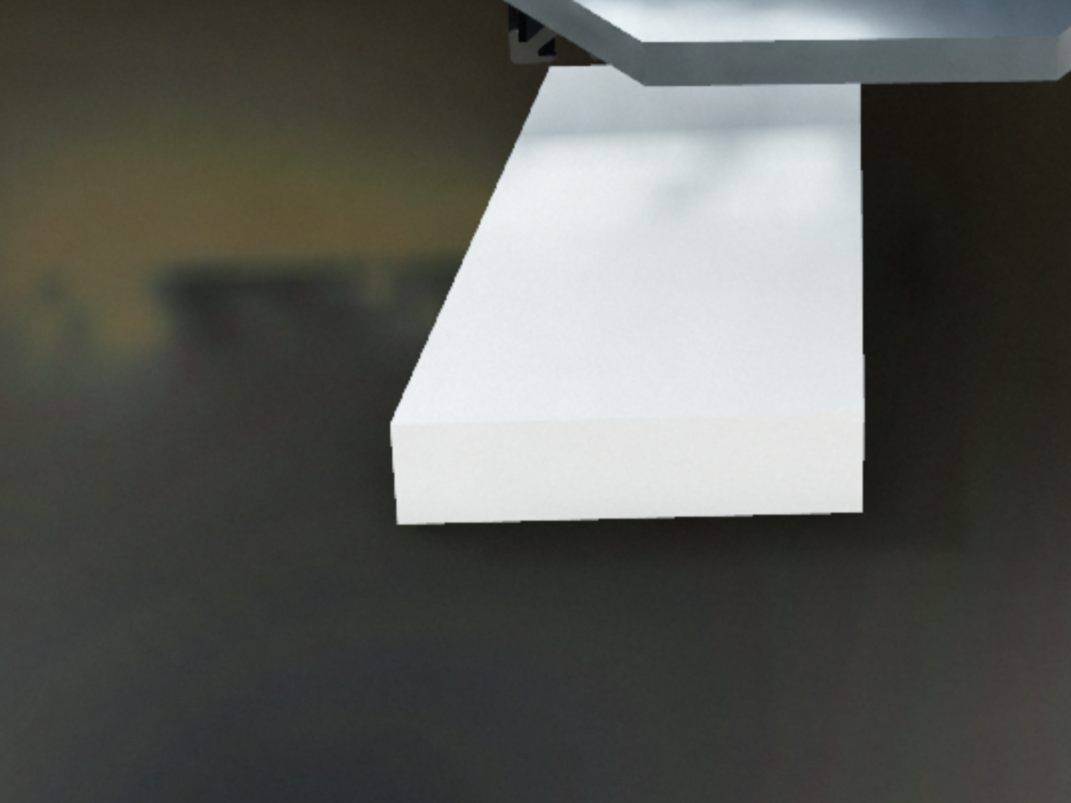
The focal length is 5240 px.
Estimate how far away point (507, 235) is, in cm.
113.9
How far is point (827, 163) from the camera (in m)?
1.155
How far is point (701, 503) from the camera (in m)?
1.117
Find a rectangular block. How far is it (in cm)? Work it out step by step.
Location: (663, 237)
Endpoints: (448, 295), (862, 295)
Size in the image = 862 - 448 = 414 px
Real size ~ 8.9 cm
Depth = focal length * real size / size in the image = 5240 * 8.9 / 414 = 112.6 cm
